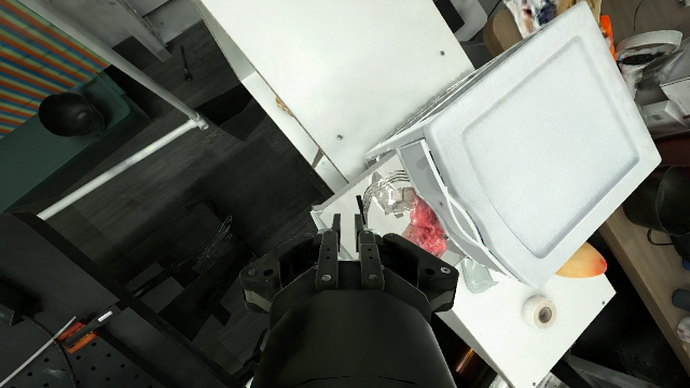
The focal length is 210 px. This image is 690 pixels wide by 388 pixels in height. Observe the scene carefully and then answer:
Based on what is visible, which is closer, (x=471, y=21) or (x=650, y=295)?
(x=650, y=295)

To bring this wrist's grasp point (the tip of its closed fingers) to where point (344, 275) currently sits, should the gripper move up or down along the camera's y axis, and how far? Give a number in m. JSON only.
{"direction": "down", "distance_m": 0.019}

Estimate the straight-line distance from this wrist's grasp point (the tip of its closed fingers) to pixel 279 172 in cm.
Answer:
97.5

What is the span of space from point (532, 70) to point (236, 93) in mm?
984

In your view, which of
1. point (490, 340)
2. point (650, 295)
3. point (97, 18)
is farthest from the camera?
point (97, 18)

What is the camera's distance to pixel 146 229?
1009 mm

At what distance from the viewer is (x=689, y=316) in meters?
0.62

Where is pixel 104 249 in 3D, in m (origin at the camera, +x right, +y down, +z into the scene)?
(-1.101, 0.254, 0.980)

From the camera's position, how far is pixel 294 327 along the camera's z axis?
7.4cm

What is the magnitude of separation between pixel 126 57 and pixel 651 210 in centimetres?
176.5

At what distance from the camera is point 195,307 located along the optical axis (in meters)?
0.51

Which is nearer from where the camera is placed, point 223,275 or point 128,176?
point 223,275

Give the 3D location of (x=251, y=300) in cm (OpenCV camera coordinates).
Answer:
(-5.5, 6.3, 12.7)

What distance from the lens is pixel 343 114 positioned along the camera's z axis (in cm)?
32.6

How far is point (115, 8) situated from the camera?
719mm

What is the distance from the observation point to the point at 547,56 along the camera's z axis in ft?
0.60

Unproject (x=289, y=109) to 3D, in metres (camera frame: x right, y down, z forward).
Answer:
(-0.080, -0.123, 0.311)

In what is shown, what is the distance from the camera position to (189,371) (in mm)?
348

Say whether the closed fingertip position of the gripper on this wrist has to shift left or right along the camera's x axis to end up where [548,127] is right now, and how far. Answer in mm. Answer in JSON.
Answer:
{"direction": "right", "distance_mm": 176}

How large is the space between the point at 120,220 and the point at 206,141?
52.4 cm

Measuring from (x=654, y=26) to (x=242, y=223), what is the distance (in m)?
1.54

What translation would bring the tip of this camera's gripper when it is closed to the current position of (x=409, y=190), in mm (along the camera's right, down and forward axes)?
(75, -34, 43)

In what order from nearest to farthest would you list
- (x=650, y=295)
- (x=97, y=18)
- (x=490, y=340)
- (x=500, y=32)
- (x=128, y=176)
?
(x=490, y=340), (x=500, y=32), (x=650, y=295), (x=97, y=18), (x=128, y=176)

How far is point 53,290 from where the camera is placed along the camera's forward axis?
1.008ft

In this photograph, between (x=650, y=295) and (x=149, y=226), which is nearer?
(x=650, y=295)

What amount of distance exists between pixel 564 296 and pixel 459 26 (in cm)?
94.2

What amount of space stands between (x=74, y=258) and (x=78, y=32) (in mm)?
526
